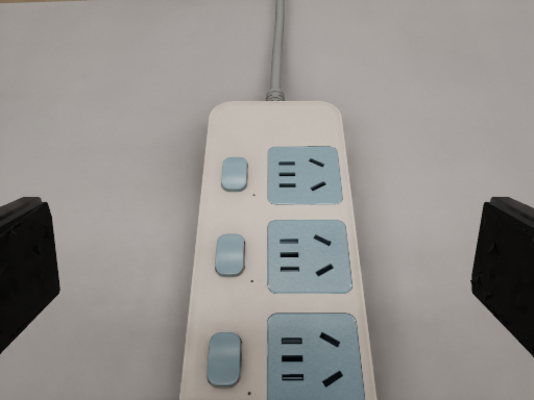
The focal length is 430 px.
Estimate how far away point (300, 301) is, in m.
0.168
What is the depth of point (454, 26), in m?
0.306
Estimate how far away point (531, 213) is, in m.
0.084
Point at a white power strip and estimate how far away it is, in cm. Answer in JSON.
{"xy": [288, 331], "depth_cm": 16.1}
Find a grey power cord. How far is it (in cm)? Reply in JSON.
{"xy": [276, 77], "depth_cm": 25.4}
